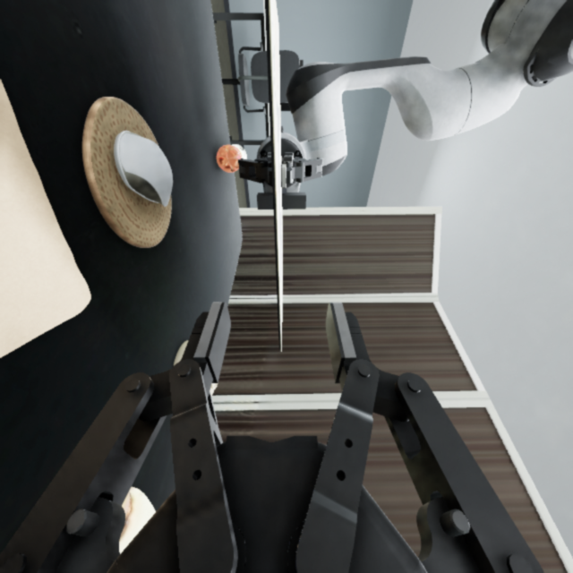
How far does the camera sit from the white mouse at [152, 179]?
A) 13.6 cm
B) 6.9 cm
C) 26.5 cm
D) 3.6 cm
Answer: C)
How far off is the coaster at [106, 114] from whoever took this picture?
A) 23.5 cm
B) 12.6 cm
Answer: A)
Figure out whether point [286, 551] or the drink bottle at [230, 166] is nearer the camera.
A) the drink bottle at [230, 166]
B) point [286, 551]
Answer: B)
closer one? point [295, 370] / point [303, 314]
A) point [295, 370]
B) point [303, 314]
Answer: A)
